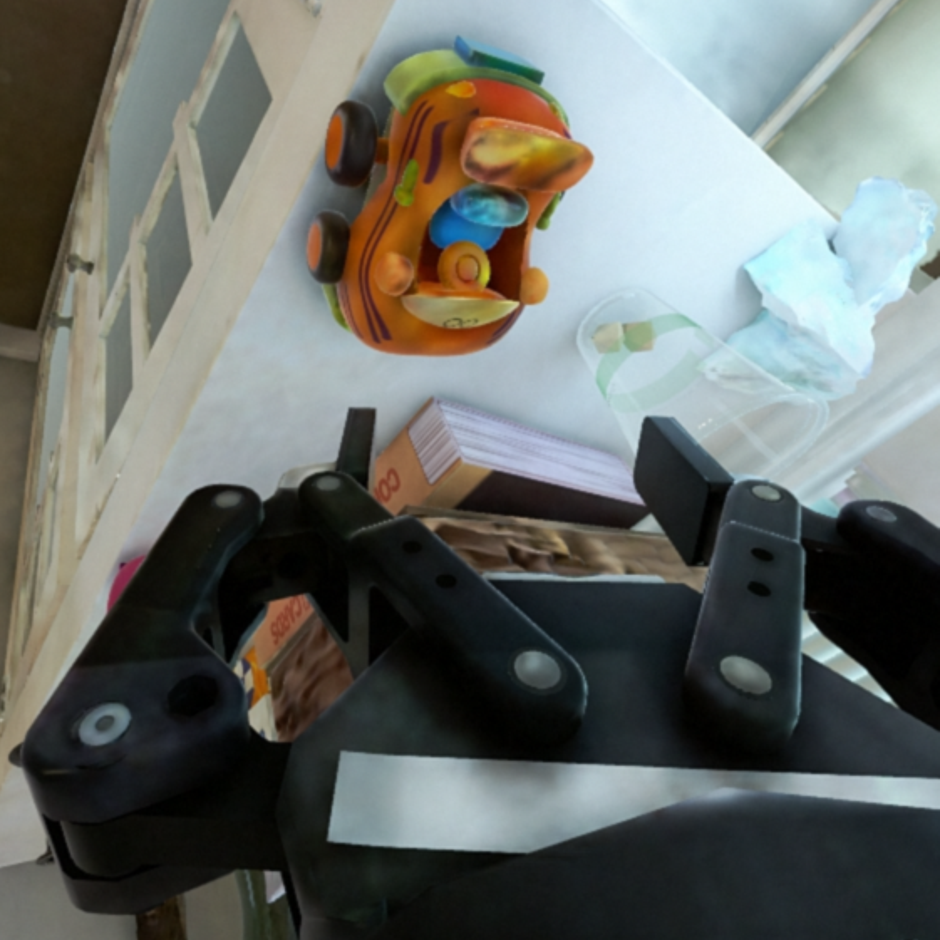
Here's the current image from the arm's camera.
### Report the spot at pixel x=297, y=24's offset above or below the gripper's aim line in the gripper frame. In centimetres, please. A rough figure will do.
The gripper should go 14 centimetres up.

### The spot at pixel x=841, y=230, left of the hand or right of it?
Right, judging by the image.

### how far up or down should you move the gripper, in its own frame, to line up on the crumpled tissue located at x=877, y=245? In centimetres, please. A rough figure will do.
You'd move 2 centimetres up.

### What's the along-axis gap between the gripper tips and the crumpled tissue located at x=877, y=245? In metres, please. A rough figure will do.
About 0.20 metres along the axis.

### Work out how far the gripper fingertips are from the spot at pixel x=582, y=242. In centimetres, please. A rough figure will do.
Looks like 18 centimetres.

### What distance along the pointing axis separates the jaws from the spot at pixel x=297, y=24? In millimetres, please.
Around 274 millimetres to go.

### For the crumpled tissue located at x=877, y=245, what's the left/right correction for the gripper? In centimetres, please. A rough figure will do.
About 25 centimetres to the right, I think.

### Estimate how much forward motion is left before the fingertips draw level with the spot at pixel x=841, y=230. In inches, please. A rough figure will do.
Roughly 9 inches.

